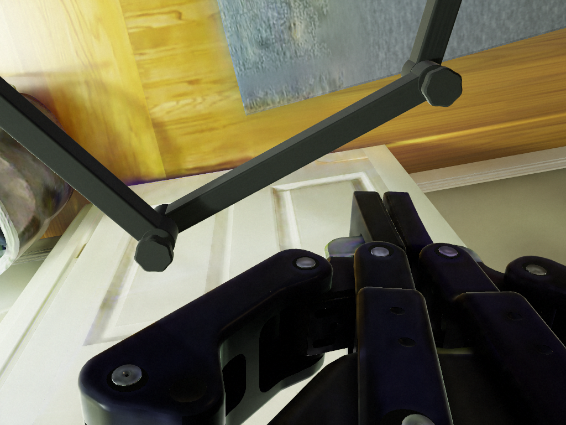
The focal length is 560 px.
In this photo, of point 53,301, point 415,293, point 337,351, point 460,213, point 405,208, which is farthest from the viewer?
point 460,213

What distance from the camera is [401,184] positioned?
1.36 metres

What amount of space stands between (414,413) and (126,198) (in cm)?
37.1

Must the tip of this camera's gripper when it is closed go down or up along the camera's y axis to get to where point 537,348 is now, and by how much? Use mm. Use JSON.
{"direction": "down", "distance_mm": 19}

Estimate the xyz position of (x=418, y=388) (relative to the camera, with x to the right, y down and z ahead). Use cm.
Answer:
(1.9, 2.5, 8.0)

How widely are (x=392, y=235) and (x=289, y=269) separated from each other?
0.04m

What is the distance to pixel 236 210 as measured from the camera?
1369 mm

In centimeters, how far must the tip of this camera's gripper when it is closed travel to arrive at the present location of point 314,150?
26.6

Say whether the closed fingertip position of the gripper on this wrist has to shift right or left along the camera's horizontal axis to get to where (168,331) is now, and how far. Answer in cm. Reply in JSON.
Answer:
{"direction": "left", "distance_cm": 4.9}

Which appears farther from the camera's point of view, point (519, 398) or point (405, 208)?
point (405, 208)

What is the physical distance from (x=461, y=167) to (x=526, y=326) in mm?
1694

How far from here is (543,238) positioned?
1271mm

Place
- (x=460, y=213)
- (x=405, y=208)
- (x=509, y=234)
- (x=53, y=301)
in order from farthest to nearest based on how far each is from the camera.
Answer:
(x=460, y=213) → (x=509, y=234) → (x=53, y=301) → (x=405, y=208)

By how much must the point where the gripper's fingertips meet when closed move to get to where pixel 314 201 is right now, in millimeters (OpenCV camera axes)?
(48, -30, 1176)

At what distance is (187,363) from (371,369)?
0.03 m

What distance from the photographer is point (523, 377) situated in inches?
3.35

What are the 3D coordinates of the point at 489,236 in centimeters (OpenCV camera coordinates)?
(49.1, 5.7, 132.0)

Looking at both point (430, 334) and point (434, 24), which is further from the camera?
point (434, 24)

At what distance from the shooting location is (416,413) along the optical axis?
0.08m

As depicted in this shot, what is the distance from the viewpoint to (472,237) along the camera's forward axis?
52.40 inches

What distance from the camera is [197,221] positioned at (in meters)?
0.45

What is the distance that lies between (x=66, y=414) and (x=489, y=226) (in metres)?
1.03

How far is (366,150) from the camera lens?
1.64 metres

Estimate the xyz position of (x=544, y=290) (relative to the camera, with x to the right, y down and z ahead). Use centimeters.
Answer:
(5.5, 1.6, 11.7)

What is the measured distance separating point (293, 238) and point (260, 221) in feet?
0.42

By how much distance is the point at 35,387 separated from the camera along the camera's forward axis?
848 millimetres
